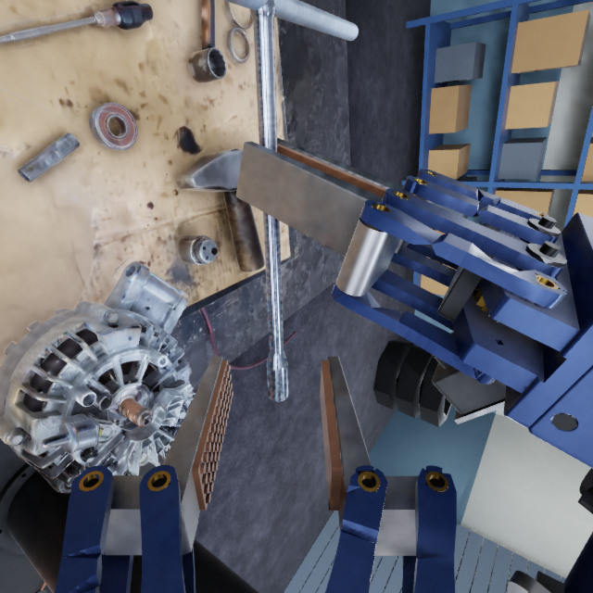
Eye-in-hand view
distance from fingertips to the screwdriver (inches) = 14
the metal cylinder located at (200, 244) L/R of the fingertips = left
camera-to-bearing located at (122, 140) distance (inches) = 14
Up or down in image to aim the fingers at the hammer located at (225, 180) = up
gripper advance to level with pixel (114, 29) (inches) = 11
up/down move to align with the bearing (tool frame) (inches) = up by 3
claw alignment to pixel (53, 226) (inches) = left by 8 / up by 0
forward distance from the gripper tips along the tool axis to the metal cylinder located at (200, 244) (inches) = 11
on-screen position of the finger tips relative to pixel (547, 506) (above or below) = above
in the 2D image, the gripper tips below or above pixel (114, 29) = below
